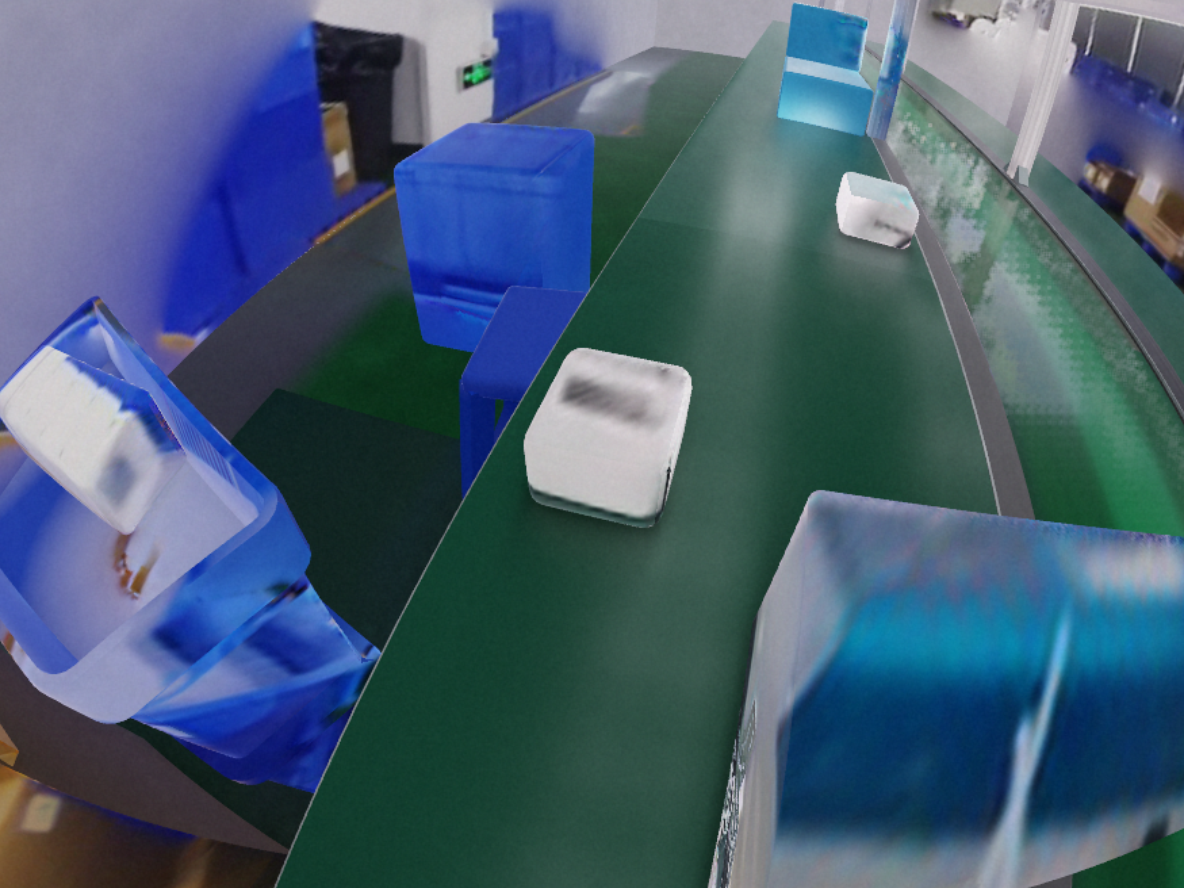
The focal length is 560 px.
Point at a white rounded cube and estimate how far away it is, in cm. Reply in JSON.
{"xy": [575, 463], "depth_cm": 29.7}
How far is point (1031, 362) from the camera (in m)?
0.498
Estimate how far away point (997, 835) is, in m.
0.116
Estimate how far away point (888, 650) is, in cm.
16.6
